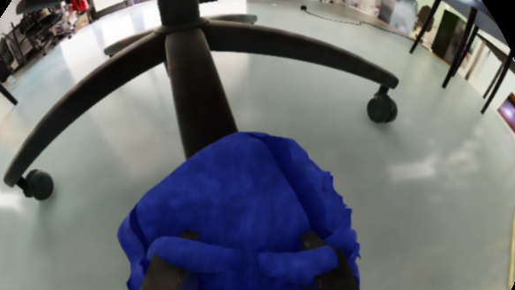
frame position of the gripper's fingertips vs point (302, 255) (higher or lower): higher
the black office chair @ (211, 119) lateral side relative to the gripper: left
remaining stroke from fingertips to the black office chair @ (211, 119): 0.05 m
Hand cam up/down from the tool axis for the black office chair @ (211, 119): up
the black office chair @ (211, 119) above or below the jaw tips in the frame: above
